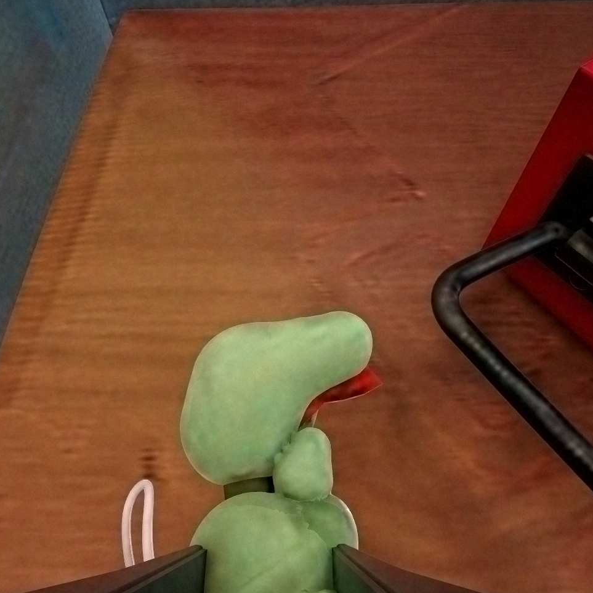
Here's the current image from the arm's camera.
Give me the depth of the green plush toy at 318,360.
103 mm.
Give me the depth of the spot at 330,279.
198 mm.
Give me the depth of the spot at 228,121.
249 mm.
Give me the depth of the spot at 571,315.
179 mm.
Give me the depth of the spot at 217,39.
287 mm.
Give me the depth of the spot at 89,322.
189 mm.
